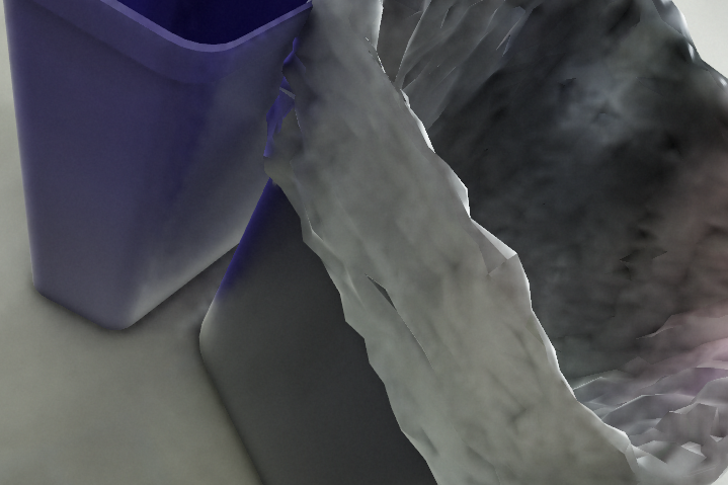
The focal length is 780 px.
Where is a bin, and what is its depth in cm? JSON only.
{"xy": [473, 118], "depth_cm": 59.3}
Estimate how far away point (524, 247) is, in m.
0.604
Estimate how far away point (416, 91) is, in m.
0.536
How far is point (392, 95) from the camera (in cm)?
36.2
